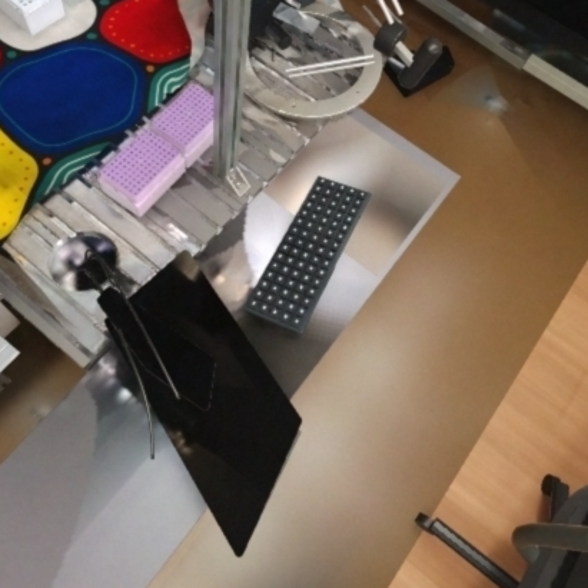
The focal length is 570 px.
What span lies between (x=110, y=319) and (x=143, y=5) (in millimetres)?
656

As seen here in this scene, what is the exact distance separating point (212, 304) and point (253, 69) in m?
0.482

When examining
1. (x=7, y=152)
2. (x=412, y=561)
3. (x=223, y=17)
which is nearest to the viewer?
(x=223, y=17)

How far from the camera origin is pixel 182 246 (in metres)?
0.898

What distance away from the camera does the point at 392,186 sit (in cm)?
100.8

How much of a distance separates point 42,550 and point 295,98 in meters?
0.826

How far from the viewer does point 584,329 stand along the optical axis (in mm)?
1774

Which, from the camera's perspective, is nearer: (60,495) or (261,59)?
(60,495)

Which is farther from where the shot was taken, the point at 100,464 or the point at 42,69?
the point at 42,69

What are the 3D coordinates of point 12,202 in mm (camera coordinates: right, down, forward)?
(-452, -147, 886)

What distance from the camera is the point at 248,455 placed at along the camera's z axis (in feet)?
2.562

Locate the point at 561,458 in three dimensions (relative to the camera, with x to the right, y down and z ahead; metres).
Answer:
(0.740, 0.454, 1.616)

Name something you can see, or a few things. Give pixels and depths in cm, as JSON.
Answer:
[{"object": "purple pipette tip box", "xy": [193, 120], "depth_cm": 91.7}, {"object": "keyboard", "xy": [309, 231], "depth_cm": 93.9}, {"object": "black panel", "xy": [195, 384], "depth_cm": 78.6}]

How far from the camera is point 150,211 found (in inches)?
35.98

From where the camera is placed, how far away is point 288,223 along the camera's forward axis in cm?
95.4

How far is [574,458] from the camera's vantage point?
162.1cm

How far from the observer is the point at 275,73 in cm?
106.5

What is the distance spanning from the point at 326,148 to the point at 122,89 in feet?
1.254
